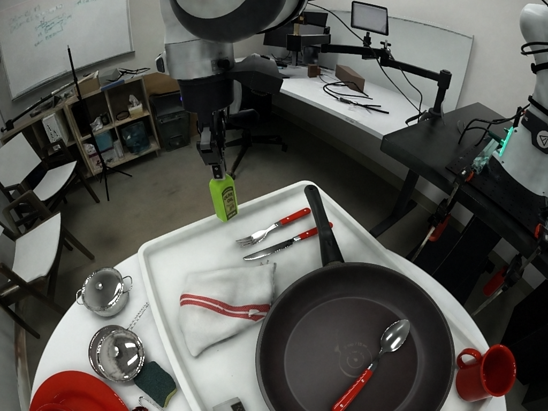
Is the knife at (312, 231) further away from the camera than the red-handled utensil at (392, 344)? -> yes
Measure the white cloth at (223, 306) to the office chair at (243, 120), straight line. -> 157.4 centimeters
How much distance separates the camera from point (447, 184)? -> 39.3 centimeters
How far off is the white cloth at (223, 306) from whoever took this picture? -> 36.1 centimeters
